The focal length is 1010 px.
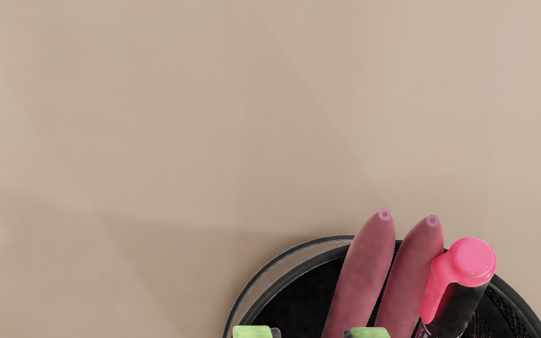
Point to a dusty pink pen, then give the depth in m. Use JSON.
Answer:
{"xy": [405, 284], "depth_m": 0.219}

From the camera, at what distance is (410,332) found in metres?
0.252

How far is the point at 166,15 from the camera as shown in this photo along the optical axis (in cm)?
33.4

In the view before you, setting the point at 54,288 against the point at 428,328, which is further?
the point at 54,288

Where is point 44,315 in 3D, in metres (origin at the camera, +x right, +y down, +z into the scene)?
(-0.074, 0.048, 0.327)

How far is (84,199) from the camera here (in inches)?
12.98

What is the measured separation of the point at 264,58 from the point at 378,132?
4.5 centimetres

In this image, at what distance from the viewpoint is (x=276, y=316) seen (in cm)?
32.7

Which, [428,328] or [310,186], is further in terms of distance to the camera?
[310,186]

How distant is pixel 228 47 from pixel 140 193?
0.056 metres

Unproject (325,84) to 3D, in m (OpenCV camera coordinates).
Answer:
(0.018, -0.028, 0.334)

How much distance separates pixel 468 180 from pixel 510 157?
16mm

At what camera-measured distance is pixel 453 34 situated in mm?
336

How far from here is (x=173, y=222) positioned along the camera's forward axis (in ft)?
1.083

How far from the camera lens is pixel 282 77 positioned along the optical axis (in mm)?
334

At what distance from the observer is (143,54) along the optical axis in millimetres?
333

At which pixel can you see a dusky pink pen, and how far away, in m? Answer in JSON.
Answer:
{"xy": [351, 299], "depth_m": 0.229}

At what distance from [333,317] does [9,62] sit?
0.151 metres

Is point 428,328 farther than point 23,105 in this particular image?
No
